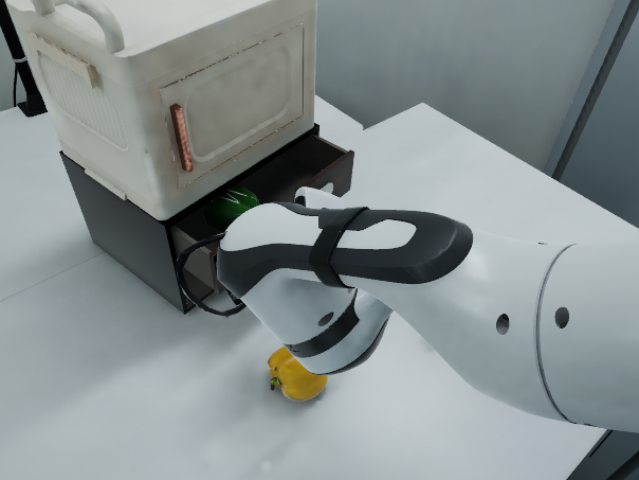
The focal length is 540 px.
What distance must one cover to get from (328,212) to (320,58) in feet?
4.69

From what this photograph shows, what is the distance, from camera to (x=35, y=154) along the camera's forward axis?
47.84 inches

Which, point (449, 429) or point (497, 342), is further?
point (449, 429)

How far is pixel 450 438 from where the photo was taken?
0.78m

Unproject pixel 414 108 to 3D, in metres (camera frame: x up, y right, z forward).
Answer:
(0.343, 0.249, 1.411)

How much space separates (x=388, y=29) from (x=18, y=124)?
3.383 ft

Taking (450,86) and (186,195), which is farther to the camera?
(450,86)

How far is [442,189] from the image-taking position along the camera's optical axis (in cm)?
118.2

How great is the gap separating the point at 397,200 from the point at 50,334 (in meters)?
0.70

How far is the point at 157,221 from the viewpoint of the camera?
2.545 ft

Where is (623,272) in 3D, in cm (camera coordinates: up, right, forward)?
(-1.7, 15.7, 27.4)

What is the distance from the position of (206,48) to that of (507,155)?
844 mm

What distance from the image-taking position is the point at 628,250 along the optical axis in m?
0.29

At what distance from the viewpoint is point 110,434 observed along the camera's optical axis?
0.76 metres

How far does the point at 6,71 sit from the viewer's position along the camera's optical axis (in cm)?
131.1

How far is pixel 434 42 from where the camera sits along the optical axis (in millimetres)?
1586

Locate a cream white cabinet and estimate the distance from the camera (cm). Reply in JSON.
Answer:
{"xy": [109, 46], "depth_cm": 59.9}

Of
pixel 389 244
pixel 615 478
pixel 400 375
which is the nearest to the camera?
pixel 389 244
